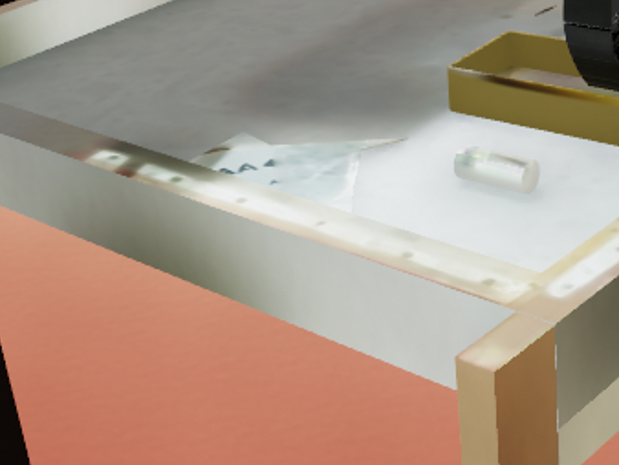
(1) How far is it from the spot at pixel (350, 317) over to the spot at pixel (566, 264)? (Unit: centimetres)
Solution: 9.3 centimeters
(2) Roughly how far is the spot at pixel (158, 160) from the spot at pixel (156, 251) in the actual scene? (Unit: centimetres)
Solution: 4.3 centimeters
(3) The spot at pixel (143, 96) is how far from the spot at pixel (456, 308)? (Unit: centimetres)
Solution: 35.4 centimeters
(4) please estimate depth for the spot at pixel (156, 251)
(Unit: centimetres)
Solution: 61.9 centimeters
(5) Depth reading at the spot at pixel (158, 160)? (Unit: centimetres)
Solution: 62.3 centimeters
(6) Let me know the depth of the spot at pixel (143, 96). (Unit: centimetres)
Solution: 79.3 centimeters
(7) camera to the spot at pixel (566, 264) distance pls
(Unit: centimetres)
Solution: 49.8 centimeters
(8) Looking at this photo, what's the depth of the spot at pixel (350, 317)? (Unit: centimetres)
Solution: 54.0 centimeters
